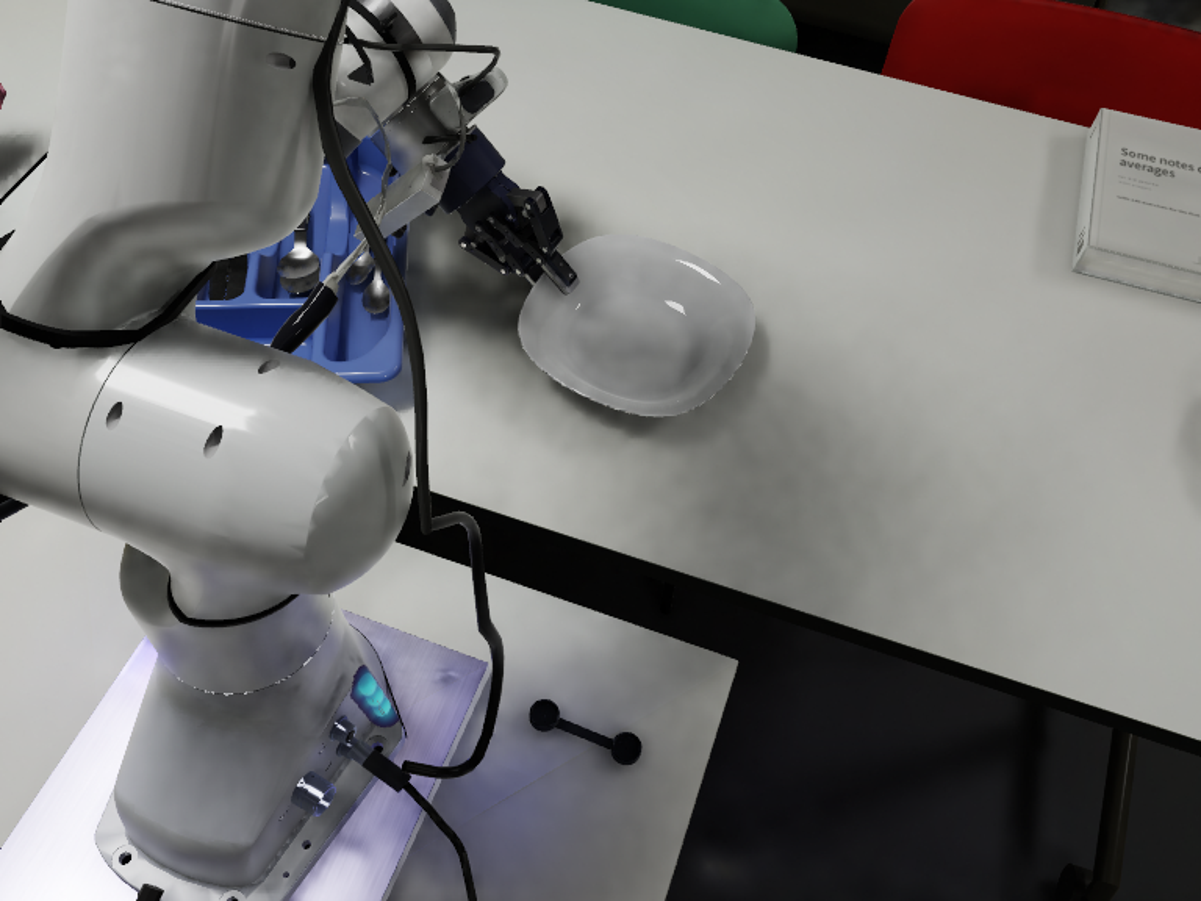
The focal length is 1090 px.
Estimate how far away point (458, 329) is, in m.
1.07
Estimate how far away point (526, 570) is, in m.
1.75
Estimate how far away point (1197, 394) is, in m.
1.07
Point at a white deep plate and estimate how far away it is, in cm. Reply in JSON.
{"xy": [605, 346], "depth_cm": 105.9}
